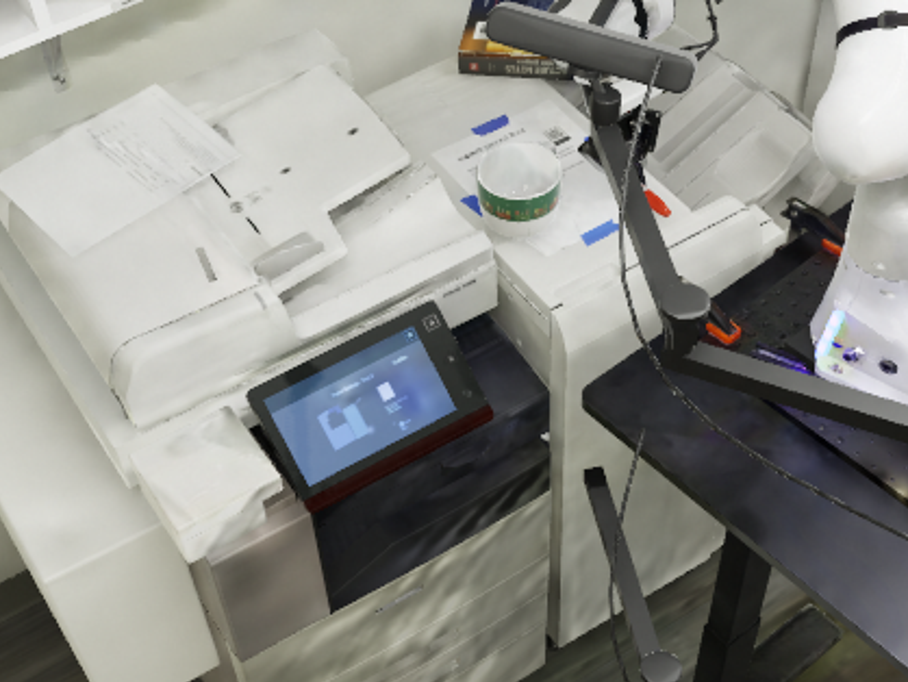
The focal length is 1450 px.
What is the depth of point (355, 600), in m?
2.117
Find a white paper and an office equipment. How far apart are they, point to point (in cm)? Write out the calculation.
White paper: at (111, 183), depth ≈ 195.8 cm
Office equipment: at (303, 192), depth ≈ 196.9 cm
Difference across the image ≈ 25.7 cm
Depth difference = 196.9 − 195.8 = 1.1 cm
Straight-line distance = √(difference across the image² + depth difference²) = √(25.7² + 1.1²) = 25.7 cm
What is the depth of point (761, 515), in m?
1.612
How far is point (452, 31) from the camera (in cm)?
254.2
